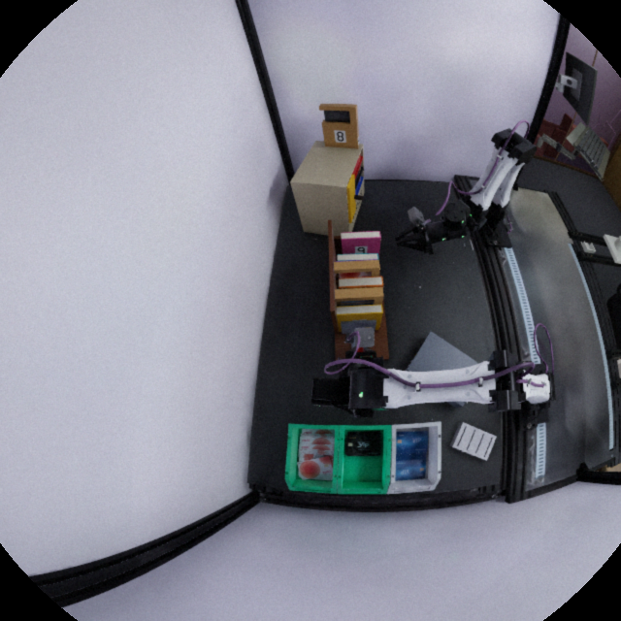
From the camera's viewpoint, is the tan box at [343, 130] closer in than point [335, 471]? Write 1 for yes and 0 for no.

0

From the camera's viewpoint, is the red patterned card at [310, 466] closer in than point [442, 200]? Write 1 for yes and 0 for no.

1

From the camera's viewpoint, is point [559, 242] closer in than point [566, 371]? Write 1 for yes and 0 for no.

0

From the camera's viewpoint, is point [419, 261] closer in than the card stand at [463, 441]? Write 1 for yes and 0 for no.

0

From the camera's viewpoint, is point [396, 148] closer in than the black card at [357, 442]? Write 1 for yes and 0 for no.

0

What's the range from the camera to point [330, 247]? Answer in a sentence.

Point [330, 247] lies at roughly 26.4 inches from the camera.

